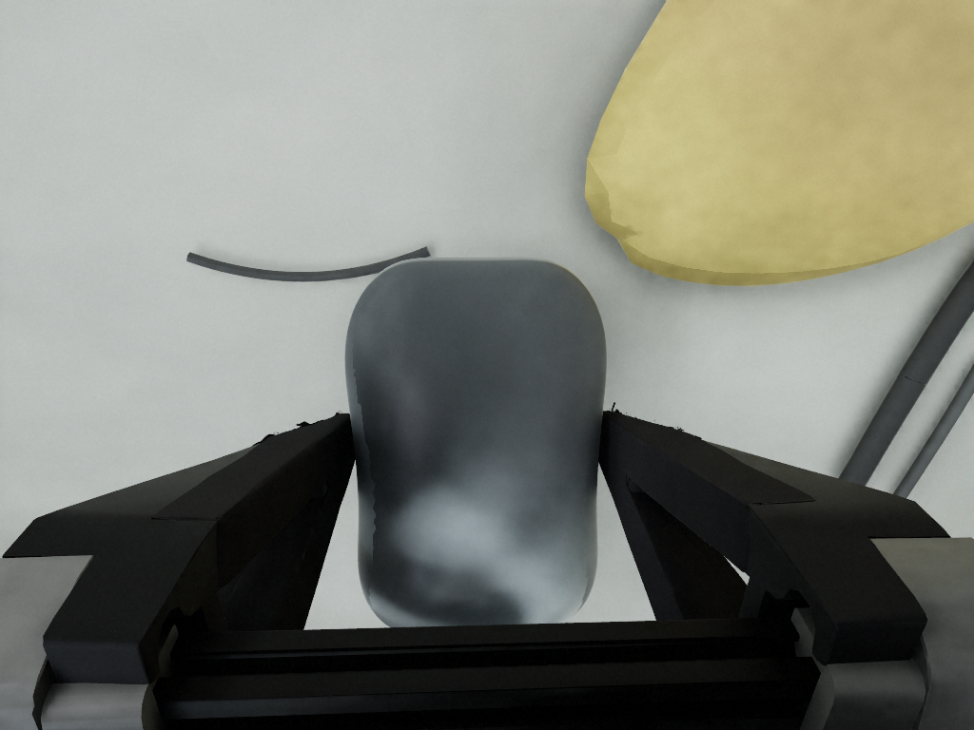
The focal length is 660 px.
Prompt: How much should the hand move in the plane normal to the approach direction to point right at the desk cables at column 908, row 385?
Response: right by 13.3 cm and down by 1.1 cm

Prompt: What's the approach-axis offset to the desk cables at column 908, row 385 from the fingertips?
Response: 3.4 cm

